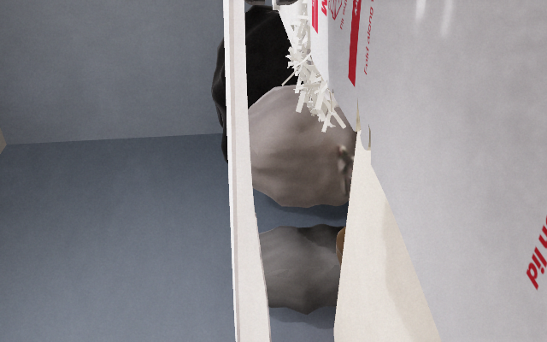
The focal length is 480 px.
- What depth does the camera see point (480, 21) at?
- roughly 0.226 m
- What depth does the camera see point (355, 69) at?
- roughly 0.500 m
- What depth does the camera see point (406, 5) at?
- roughly 0.337 m
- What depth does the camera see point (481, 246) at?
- roughly 0.232 m
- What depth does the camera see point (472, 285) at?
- roughly 0.247 m
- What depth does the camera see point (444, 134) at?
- roughly 0.276 m
